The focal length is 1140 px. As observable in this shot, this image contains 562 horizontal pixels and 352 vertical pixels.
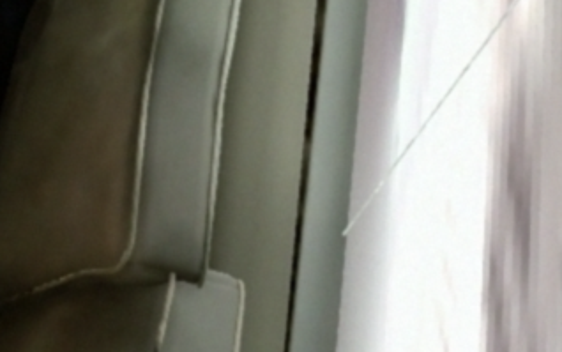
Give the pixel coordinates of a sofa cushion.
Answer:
[149,149]

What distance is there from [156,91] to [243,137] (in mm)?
225

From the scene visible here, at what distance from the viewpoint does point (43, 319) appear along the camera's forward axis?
138.6cm

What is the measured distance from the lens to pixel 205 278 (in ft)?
4.199

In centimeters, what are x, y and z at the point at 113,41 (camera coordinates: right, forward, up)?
(-19.9, 136.3, 16.0)

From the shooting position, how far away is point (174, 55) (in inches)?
51.73

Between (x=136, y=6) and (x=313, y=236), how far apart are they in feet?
1.578

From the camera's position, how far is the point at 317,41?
2.189 meters

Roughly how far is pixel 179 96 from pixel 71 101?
0.167 m

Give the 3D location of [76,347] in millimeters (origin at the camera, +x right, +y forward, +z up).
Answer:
(-231, 1292, -194)

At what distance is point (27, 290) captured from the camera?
142.3 cm

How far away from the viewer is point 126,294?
1278 mm

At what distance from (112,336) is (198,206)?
0.172m

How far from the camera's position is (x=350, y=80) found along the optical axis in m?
1.773

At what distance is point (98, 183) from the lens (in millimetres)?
1287
